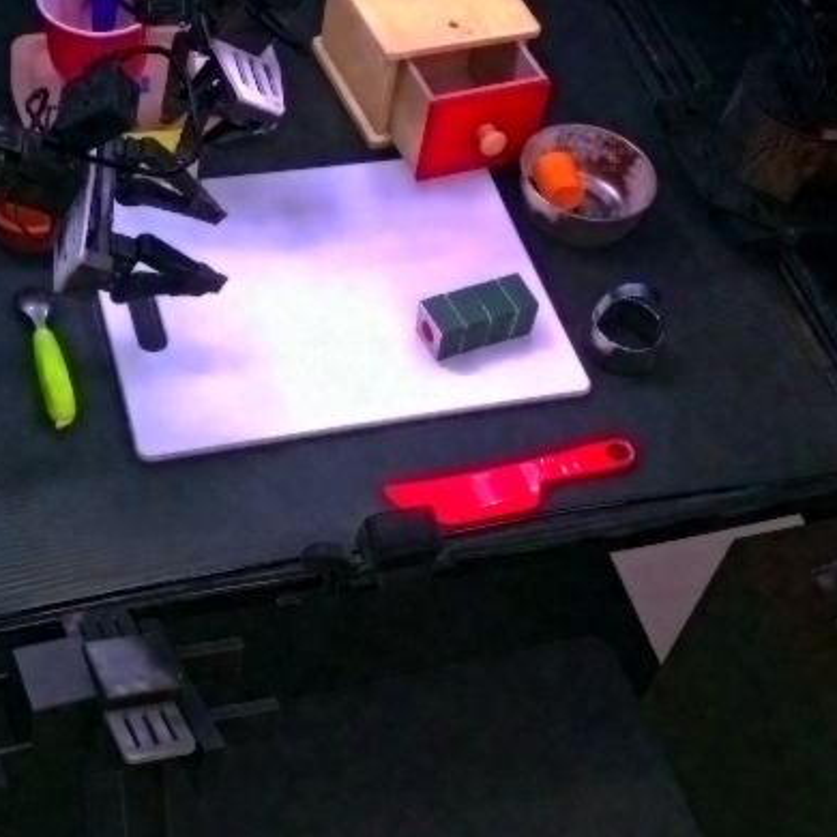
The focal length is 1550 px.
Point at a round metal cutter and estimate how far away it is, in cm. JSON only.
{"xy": [634, 314], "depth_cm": 127.5}
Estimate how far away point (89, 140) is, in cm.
99.0
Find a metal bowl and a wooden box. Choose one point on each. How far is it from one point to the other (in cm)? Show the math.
Metal bowl: at (632, 170), depth: about 137.6 cm
Wooden box: at (449, 41), depth: about 132.2 cm
Gap across the image: about 19.4 cm
Depth gap = 137.6 - 132.2 = 5.4 cm
Total distance = sqrt(gap across the image^2 + depth gap^2) = sqrt(19.4^2 + 5.4^2) = 20.1 cm
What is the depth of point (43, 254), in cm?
124.4
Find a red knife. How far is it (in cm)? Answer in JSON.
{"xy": [456, 505], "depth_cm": 114.2}
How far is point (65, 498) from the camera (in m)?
1.10
